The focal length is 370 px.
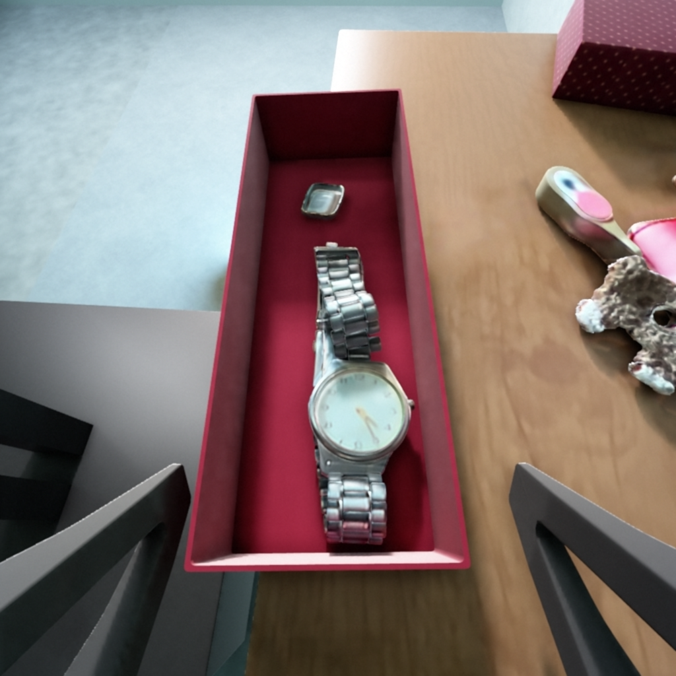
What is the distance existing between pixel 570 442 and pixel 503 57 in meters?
0.232

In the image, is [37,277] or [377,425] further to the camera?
[37,277]

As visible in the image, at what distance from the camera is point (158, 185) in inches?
48.19

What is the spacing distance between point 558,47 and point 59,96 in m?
1.897

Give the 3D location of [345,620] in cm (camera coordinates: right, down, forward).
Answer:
(0.2, 8.1, 10.7)

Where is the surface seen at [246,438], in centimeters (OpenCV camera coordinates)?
(-3.1, 3.4, 12.8)

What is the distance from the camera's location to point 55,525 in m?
0.560

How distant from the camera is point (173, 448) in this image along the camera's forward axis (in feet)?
1.987

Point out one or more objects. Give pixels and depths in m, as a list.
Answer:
- silver watch [356,441]: 0.116 m

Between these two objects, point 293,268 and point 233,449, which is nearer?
point 233,449

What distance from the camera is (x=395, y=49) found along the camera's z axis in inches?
9.26

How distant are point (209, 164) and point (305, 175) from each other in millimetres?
1262

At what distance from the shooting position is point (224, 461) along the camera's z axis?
0.109 metres

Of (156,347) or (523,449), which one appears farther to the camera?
(156,347)

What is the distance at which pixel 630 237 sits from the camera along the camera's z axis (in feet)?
0.527

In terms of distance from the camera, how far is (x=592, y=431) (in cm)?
12.8

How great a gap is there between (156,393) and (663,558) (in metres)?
0.695

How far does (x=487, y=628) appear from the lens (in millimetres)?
105
